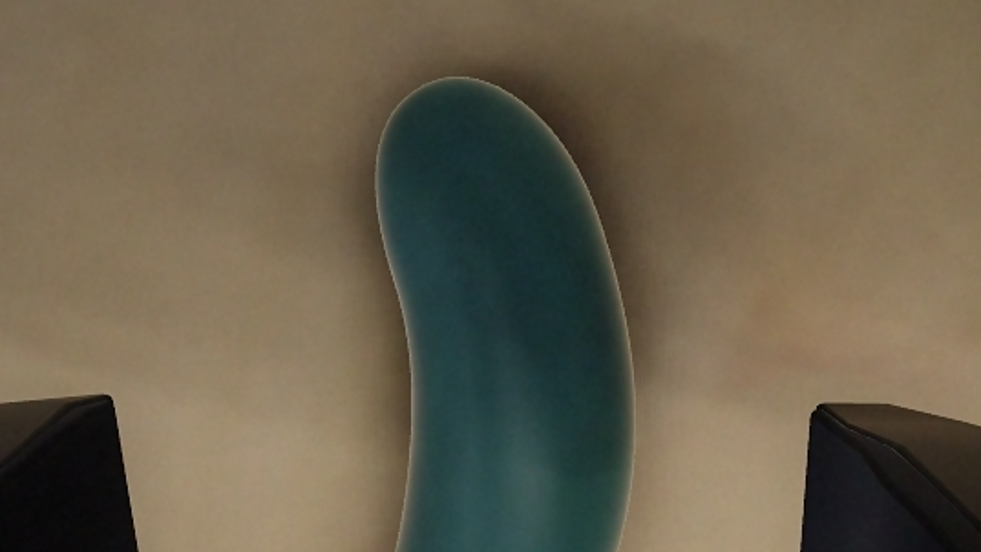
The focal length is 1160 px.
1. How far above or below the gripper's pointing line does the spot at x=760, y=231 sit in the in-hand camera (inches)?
0.6 inches up
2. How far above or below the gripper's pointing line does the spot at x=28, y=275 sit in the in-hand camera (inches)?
0.4 inches up
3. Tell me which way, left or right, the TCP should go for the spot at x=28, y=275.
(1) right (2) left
2
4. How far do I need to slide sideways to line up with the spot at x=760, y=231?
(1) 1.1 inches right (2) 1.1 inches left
1
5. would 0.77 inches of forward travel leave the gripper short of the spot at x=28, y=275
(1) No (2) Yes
2
